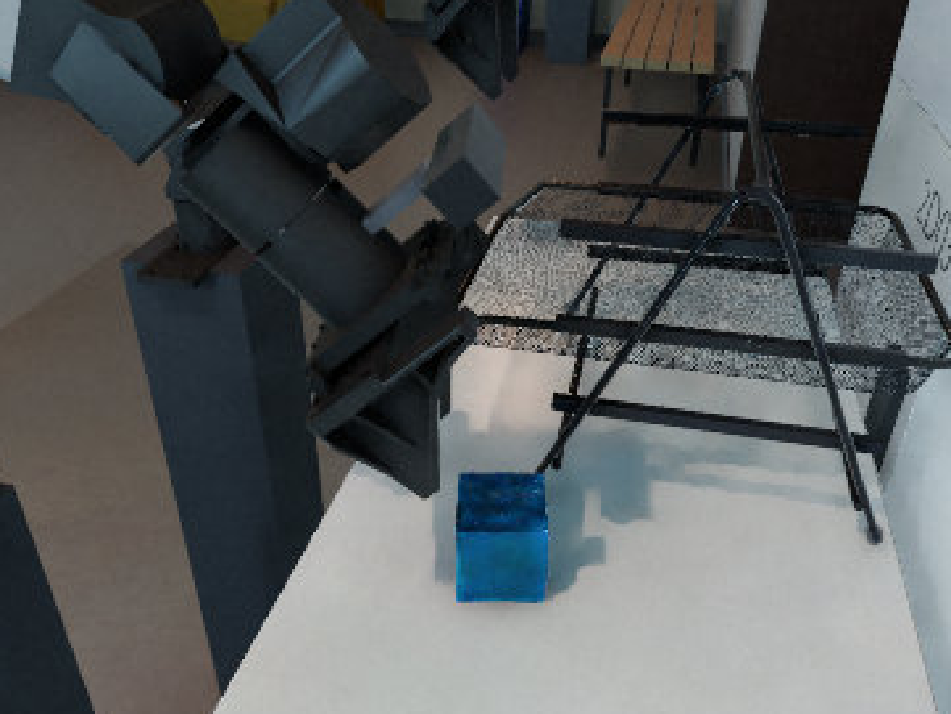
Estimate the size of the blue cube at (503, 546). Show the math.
True span ~ 8.0 cm
Edges: (503, 472), (503, 600)
Apparent span = 600 - 472 = 128 px
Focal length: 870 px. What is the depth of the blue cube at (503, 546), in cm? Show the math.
Distance from the camera = focal length * true span / apparent span = 870 * 8.0 / 128 = 54.4 cm
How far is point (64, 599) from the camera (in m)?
1.528
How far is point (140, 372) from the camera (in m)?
2.148
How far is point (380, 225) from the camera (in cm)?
42.8
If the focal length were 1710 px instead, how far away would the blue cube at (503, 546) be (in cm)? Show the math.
Distance from the camera = focal length * true span / apparent span = 1710 * 8.0 / 128 = 106.9 cm
